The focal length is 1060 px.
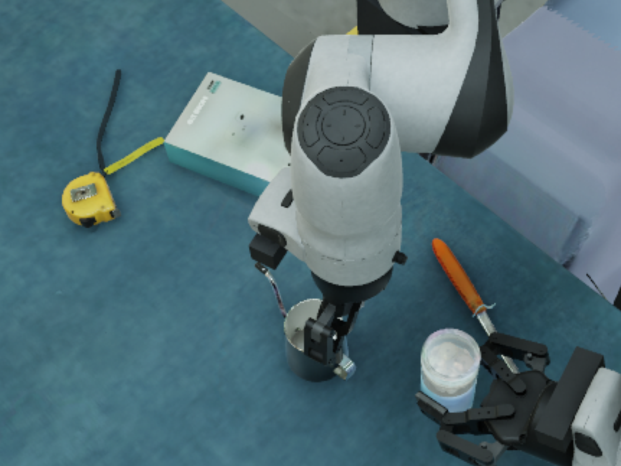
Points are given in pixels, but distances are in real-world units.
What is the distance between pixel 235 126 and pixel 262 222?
0.425 meters

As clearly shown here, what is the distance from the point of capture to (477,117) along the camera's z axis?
33.08 inches

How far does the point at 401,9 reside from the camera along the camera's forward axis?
1429 mm

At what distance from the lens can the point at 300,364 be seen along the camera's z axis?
1168 mm

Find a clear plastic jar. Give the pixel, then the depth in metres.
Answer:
(444, 393), 1.042 metres

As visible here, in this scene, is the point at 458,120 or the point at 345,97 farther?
the point at 458,120

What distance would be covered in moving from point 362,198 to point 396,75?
11.3 centimetres

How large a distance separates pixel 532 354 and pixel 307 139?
40.5 cm

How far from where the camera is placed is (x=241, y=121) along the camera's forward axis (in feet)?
4.351

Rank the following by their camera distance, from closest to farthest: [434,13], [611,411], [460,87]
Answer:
[460,87] → [611,411] → [434,13]

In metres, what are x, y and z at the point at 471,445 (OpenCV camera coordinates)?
(0.152, 0.201, 1.024)

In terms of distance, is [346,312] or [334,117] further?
[346,312]

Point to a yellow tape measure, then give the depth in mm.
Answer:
[88, 209], 1297 mm

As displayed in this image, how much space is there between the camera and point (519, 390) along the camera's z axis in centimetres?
103.6

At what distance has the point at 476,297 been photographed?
4.024 ft

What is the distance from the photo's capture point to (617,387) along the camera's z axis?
0.945 meters

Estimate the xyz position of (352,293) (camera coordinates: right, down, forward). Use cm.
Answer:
(3.6, 5.3, 94.0)

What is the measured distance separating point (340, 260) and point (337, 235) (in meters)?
0.040

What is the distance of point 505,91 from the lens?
0.848 m
